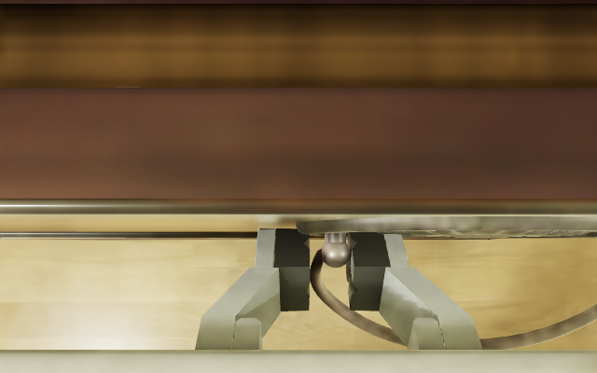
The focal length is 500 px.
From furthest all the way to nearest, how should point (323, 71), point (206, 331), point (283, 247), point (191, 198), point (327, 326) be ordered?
point (327, 326), point (323, 71), point (283, 247), point (206, 331), point (191, 198)

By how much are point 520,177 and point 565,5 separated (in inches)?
5.32

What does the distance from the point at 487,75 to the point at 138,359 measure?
0.150 metres

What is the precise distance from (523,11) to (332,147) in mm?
139

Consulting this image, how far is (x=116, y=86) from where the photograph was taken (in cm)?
18.0

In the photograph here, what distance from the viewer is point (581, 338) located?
840mm

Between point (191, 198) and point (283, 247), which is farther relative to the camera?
point (283, 247)

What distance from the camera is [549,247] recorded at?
863 mm

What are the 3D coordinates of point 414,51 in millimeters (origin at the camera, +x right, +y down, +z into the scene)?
(43, -49, 182)

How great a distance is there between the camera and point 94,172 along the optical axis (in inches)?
3.32

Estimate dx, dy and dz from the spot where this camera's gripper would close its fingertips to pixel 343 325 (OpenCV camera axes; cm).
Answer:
(6.8, 22.0, 69.3)

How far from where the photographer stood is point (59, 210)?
0.275 feet

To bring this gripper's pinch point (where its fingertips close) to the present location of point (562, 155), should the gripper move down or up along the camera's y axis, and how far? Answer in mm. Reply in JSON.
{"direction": "up", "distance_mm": 22}

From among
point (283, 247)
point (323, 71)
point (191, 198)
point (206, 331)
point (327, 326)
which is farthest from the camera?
point (327, 326)

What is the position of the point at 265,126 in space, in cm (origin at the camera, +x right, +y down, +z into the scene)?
(-0.6, -1.0, 8.6)

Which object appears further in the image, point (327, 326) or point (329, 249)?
point (327, 326)

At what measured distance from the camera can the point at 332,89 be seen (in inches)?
3.41

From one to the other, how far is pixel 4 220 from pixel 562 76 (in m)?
0.186

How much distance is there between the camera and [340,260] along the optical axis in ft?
0.442

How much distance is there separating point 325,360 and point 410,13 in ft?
0.448

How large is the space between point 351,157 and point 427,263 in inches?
32.05

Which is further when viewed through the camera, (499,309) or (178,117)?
(499,309)

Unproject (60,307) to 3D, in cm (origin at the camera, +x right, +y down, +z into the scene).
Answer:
(-40.5, 20.5, 84.4)

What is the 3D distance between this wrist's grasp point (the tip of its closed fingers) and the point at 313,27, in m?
0.083

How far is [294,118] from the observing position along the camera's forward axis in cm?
8.6

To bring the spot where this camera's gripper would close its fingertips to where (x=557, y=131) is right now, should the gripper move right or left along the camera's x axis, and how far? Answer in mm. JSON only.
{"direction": "right", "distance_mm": 36}

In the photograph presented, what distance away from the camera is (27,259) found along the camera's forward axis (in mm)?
856
